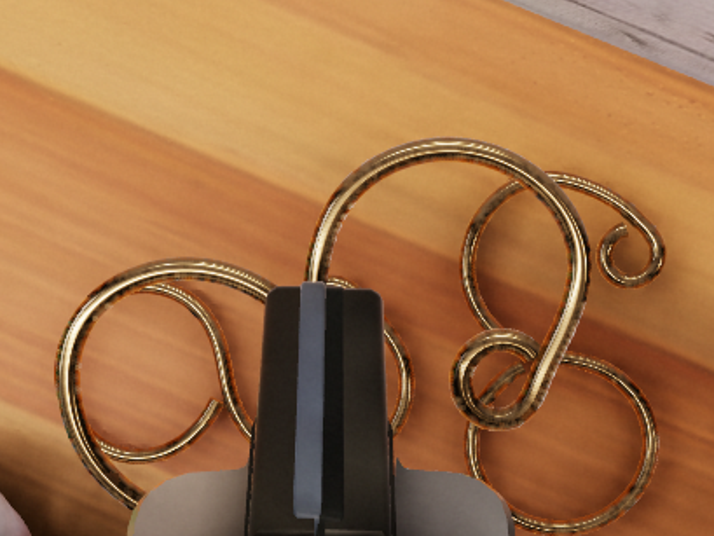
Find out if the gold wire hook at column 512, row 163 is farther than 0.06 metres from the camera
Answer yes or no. yes
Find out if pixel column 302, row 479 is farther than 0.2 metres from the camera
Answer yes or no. no
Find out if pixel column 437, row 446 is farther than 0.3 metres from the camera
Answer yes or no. no
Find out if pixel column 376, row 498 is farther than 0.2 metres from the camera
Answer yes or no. no
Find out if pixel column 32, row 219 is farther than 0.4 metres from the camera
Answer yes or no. no
